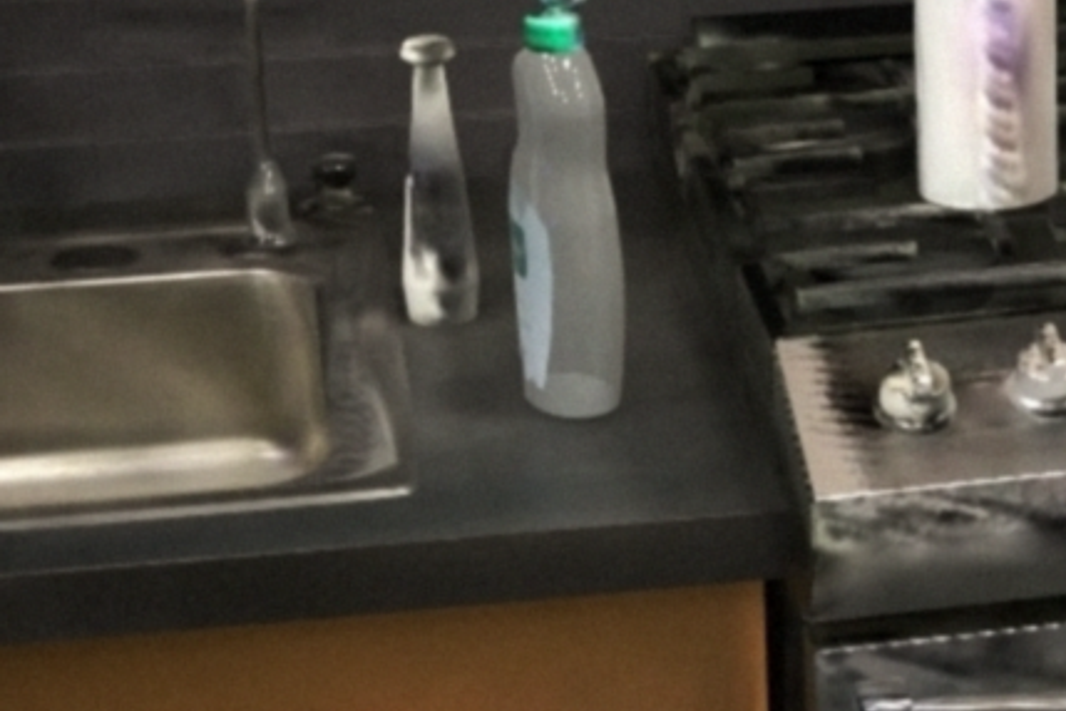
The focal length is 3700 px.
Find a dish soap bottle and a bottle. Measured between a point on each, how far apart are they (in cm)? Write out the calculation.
Dish soap bottle: at (565, 384), depth ≈ 203.0 cm
Bottle: at (446, 222), depth ≈ 217.0 cm
Gap in the image plane ≈ 12.5 cm
Depth gap = 217.0 - 203.0 = 14.0 cm
Straight-line distance = √(gap in the image plane² + depth gap²) = √(12.5² + 14.0²) = 18.8 cm
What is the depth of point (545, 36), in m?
1.988
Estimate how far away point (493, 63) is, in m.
2.444
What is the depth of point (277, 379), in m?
2.314
